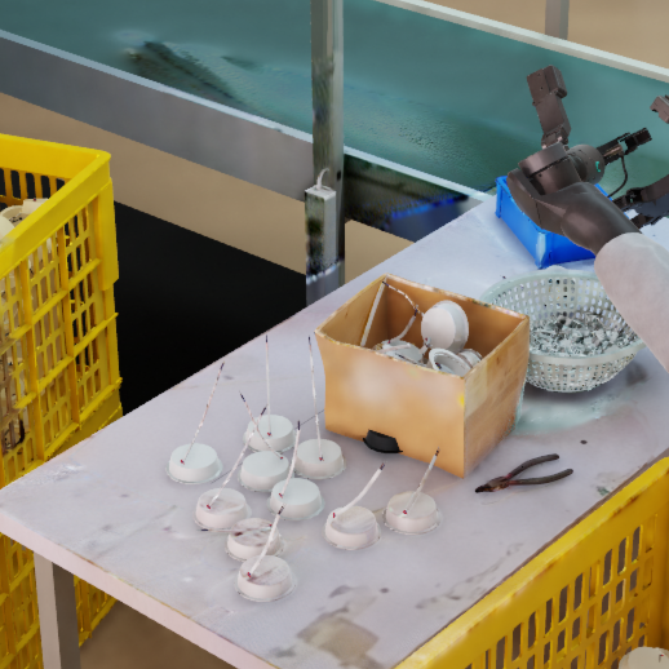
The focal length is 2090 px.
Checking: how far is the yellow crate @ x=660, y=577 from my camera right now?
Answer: 2.7 meters.
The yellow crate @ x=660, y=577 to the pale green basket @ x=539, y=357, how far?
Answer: 0.3 meters.
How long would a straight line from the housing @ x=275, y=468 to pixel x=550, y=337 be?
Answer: 0.5 meters.
